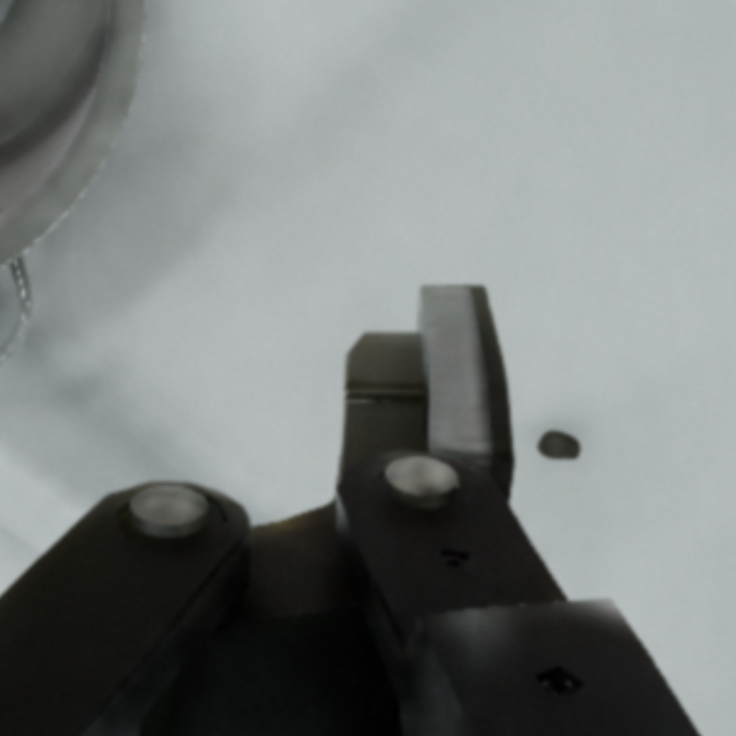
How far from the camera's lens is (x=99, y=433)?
0.289 metres

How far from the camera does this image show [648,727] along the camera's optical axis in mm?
95

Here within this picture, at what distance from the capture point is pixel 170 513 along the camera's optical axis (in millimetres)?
119

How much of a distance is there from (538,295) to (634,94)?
3.8 cm

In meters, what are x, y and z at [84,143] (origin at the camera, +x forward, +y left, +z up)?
(0.232, 0.039, 0.031)

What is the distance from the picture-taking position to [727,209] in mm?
277

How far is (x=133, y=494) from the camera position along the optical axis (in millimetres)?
123

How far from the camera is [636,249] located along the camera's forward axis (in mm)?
280

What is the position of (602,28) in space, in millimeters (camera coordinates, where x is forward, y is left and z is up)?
(263, -36, 53)

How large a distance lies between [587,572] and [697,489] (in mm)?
25

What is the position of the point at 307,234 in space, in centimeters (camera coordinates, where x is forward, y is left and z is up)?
(28.0, 1.0, 2.2)

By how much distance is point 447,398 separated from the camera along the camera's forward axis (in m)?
0.141

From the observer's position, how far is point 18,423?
0.277m

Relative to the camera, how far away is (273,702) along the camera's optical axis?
124mm
